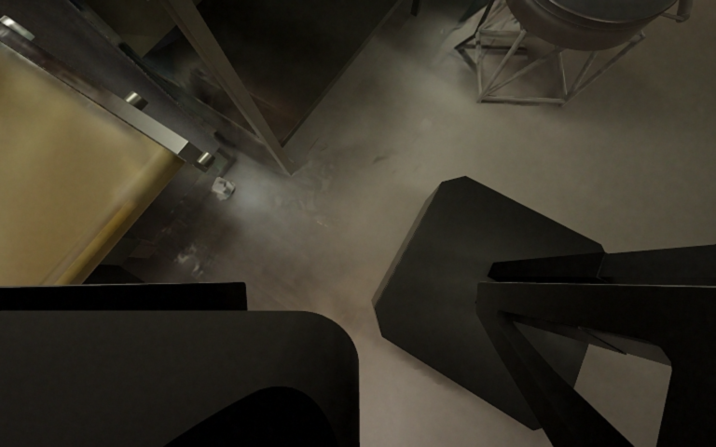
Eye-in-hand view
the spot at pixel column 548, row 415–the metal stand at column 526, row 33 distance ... 46.3 inches.
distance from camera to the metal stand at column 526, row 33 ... 32.3 inches.
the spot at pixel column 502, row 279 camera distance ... 27.2 inches.
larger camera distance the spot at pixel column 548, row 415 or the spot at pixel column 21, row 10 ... The spot at pixel column 21, row 10.
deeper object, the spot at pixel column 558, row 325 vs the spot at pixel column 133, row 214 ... The spot at pixel column 558, row 325.
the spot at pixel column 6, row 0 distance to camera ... 16.2 inches.
